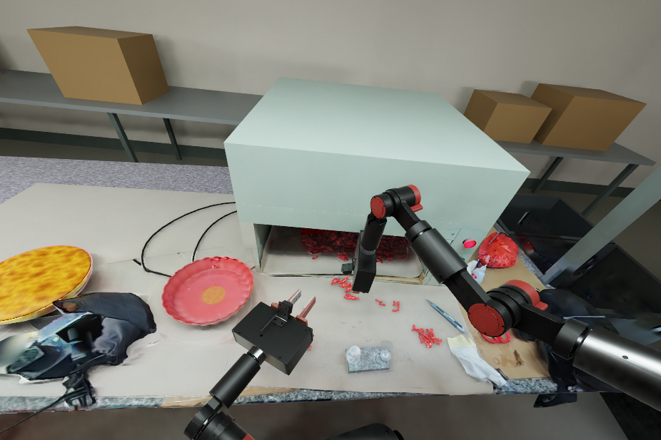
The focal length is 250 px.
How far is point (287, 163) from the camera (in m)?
0.581
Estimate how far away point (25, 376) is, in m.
0.557
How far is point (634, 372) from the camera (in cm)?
29.8
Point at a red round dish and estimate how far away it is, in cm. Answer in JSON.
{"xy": [209, 277], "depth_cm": 81.3}
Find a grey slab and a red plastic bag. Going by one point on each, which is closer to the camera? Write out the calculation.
Grey slab: at (372, 354), depth: about 66.2 cm
Red plastic bag: at (502, 247), depth: about 96.7 cm
Compare the depths: 66.2 < 96.7
Answer: grey slab
